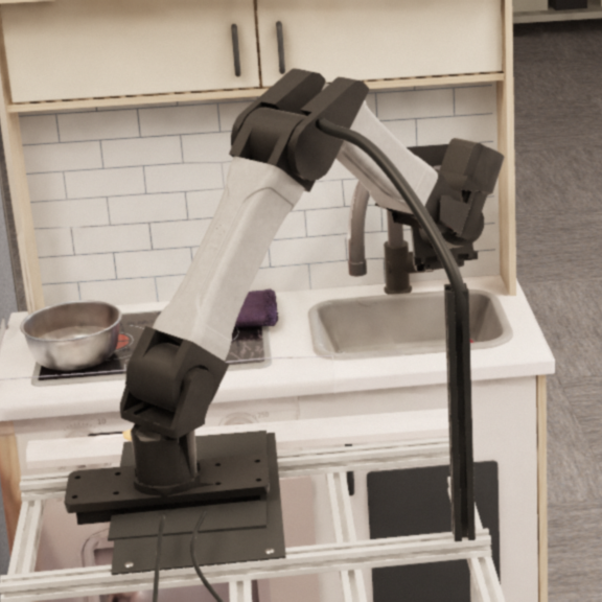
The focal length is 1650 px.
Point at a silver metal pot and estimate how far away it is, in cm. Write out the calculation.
Position in the image: (91, 323)
Opposite edges: (26, 340), (118, 330)
Span in pixels = √((118 - 26)² + (340 - 330)²) = 93 px
Physical span ≈ 10.7 cm
Depth = focal length · physical span / span in pixels = 1650 · 10.7 / 93 = 189.8 cm
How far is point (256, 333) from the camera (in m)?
2.033
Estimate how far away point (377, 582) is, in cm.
203.8
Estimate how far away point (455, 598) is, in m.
2.062
